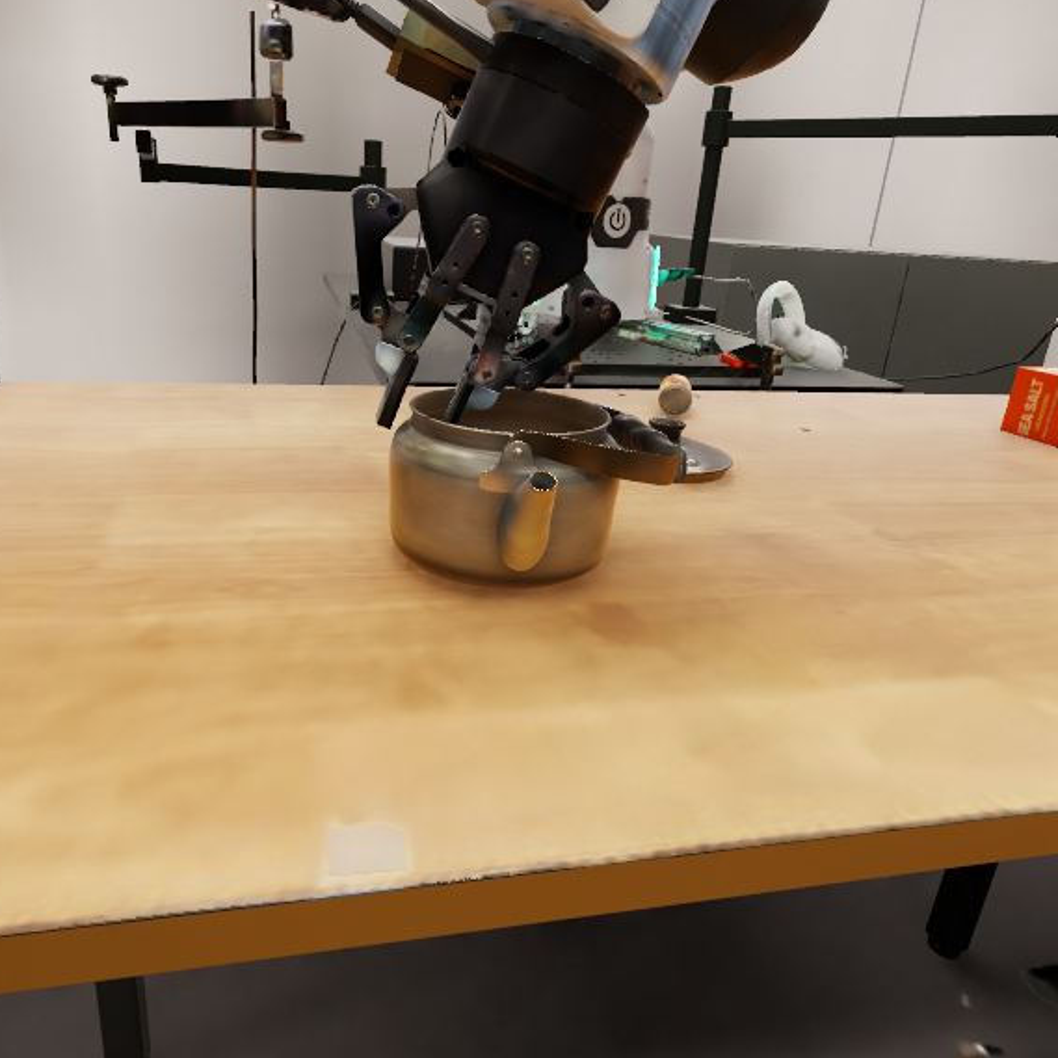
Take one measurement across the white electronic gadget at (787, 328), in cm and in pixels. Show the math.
True span ≈ 11.8 cm
Opposite edges: (760, 298), (823, 369)
Span in pixels = √((823 − 760)² + (369 − 298)²) = 95 px
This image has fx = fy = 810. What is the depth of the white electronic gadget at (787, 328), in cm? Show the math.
Depth = focal length × true span ÷ span in pixels = 810 × 11.8 ÷ 95 = 100.6 cm
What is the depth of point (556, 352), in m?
0.381
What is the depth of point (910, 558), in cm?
43.9
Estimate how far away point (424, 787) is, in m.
0.244
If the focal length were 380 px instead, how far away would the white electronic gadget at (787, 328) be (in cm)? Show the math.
Depth = focal length × true span ÷ span in pixels = 380 × 11.8 ÷ 95 = 47.2 cm
